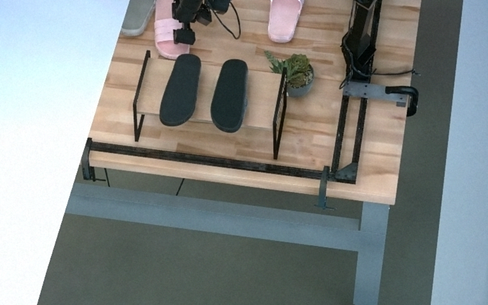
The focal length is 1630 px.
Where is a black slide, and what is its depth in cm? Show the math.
Pixel: (229, 121)
Endpoints: (214, 90), (247, 99)
Size in pixels = √((247 - 214)² + (99 - 90)²) = 34 px
Physical size ≈ 9.5 cm
Distance = focal length · physical size / size in pixels = 1630 · 9.5 / 34 = 455.4 cm
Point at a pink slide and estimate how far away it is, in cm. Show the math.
Pixel: (282, 25)
Endpoints: (269, 19), (297, 21)
Size in pixels = √((297 - 269)² + (21 - 19)²) = 28 px
Physical size ≈ 8.4 cm
Distance = focal length · physical size / size in pixels = 1630 · 8.4 / 28 = 489.0 cm
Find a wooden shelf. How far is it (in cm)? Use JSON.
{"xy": [260, 110], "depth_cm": 454.9}
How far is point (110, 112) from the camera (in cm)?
473.1
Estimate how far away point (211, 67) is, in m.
4.639
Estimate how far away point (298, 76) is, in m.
4.711
